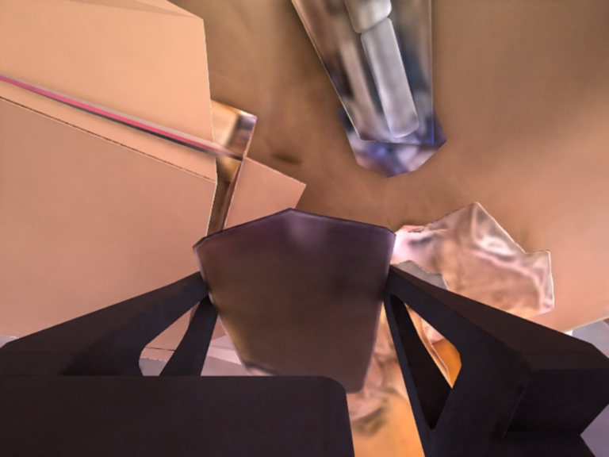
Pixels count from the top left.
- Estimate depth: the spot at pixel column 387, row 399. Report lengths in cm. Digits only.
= 40.4
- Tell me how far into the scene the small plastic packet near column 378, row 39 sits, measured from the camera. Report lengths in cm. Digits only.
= 17.7
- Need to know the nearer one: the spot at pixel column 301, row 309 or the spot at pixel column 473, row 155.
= spot at pixel column 301, row 309
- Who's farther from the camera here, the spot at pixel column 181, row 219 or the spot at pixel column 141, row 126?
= spot at pixel column 181, row 219
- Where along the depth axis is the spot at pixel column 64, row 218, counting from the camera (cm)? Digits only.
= 20.9
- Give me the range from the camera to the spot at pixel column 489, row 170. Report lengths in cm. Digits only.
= 28.7
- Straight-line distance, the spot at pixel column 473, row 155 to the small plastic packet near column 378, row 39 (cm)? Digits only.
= 16.9
